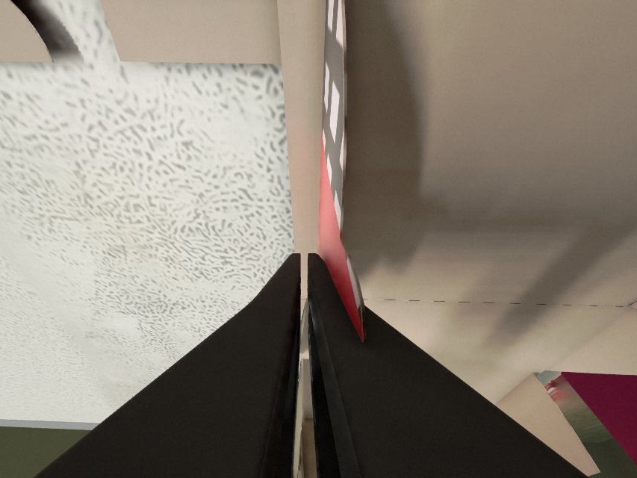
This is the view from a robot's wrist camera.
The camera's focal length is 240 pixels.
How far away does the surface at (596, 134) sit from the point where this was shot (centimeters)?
7.3 centimeters
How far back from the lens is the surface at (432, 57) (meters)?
0.057 meters
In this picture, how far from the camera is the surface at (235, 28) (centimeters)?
6.6 centimeters
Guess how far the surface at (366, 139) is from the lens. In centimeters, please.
6.9 centimeters
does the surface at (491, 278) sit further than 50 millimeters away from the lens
yep
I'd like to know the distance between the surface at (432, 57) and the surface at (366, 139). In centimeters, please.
2.2 centimeters
